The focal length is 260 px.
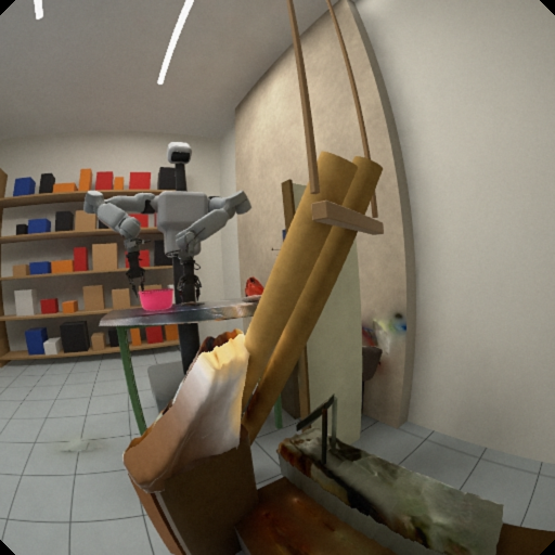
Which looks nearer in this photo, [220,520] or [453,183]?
[220,520]

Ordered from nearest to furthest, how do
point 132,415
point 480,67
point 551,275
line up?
1. point 551,275
2. point 480,67
3. point 132,415

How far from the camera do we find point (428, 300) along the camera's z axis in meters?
1.110

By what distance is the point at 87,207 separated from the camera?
1.067 meters

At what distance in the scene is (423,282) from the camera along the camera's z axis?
3.714ft

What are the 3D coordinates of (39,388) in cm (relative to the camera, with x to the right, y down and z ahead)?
(-203.0, 94.8, 144.2)

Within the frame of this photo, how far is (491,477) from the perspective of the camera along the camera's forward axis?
58.3 centimetres

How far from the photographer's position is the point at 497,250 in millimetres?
804

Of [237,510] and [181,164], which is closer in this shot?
[237,510]

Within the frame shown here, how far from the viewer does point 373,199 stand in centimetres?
62.0

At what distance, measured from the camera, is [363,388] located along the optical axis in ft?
4.426

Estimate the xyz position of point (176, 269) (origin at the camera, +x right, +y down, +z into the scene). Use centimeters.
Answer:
(-59.1, -4.7, 145.5)

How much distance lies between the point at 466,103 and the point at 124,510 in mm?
2221

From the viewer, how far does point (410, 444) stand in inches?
38.57

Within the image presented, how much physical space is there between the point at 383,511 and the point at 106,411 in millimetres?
1723

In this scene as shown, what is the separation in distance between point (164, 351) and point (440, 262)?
2865 mm

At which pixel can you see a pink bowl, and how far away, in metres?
(159,299), 1.045 metres

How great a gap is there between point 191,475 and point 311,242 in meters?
0.560
